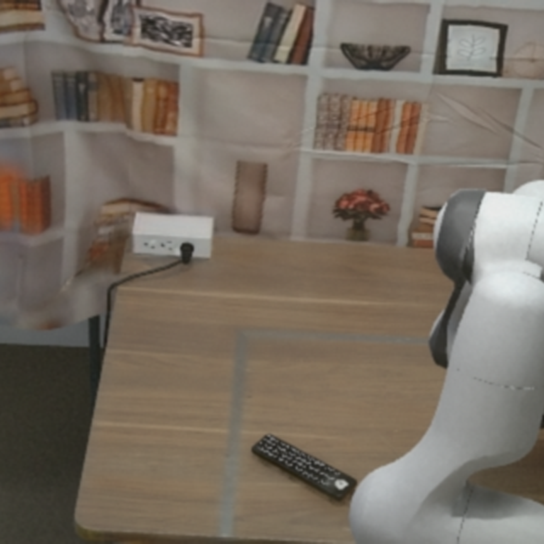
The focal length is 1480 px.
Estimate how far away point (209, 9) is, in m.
2.401
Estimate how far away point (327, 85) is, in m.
2.489
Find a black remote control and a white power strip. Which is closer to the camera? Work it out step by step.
Black remote control: pixel (318, 478), depth ≈ 216.2 cm
White power strip: pixel (150, 233), depth ≈ 259.0 cm
Comparison: 216.2 < 259.0
Closer: black remote control
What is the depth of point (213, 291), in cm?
254.5
